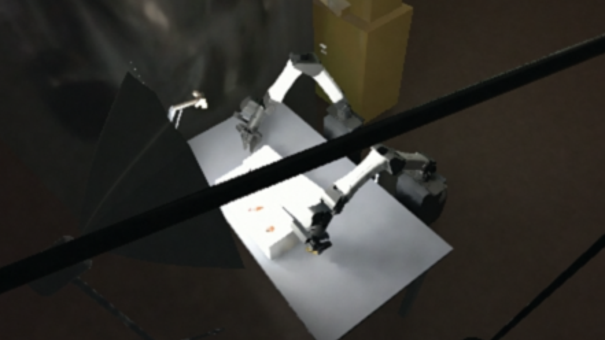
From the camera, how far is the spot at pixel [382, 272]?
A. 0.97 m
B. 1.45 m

B

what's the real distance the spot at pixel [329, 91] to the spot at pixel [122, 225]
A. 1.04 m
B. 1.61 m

B

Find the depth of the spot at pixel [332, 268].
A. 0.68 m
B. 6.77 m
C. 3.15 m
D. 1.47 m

D

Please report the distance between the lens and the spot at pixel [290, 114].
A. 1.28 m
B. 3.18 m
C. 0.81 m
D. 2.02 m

D

